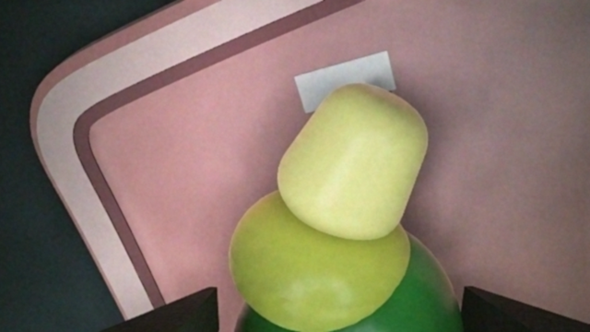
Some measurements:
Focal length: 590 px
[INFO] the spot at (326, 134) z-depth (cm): 8.6
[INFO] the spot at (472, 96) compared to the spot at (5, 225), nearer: spot at (472, 96)
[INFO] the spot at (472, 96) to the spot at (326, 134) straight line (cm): 3.5
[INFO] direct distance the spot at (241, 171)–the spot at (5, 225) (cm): 5.9
